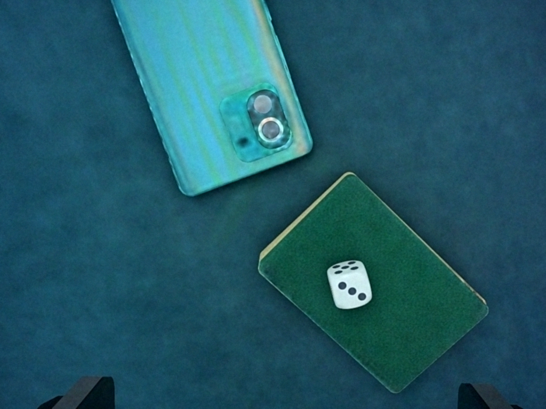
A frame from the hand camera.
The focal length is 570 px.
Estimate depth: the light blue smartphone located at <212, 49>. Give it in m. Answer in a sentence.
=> It's roughly 0.273 metres from the lens.
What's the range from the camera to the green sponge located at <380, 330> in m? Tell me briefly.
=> 0.288 metres.
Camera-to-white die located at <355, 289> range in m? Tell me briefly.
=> Estimated at 0.264 metres.
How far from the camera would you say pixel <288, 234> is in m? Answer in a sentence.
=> It's 0.278 metres away.
